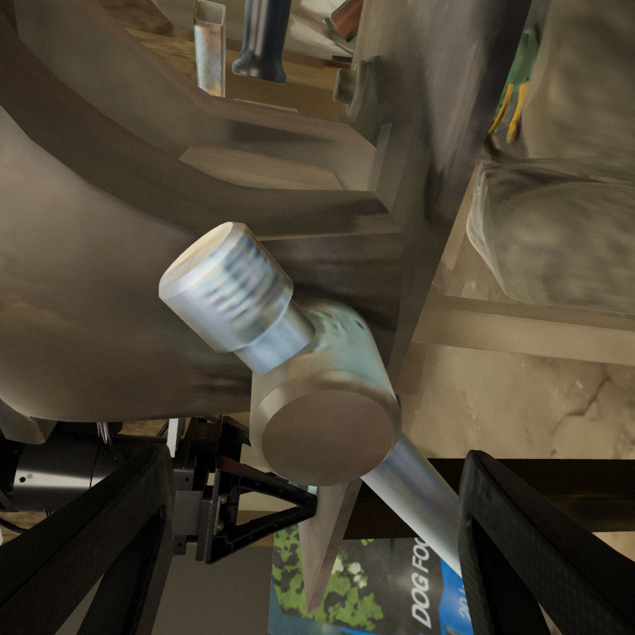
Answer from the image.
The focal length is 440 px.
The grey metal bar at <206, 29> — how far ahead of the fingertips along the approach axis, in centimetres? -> Roughly 27.9 centimetres.
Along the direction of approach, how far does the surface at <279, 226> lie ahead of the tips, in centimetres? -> Looks like 6.6 centimetres.
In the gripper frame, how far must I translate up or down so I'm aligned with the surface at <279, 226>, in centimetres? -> Go 3.6 centimetres up.
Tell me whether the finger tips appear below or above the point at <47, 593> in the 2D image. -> The finger tips appear above the point at <47, 593> in the 2D image.
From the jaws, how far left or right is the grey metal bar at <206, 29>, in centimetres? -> Close to 7.5 centimetres left.
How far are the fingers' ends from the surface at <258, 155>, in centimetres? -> Roughly 16.8 centimetres.
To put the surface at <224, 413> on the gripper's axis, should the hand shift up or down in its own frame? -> Go down.
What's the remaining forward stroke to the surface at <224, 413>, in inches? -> 2.2 inches or so.
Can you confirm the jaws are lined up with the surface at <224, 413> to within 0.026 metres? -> no
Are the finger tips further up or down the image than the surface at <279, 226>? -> In the image, the finger tips appear further down.
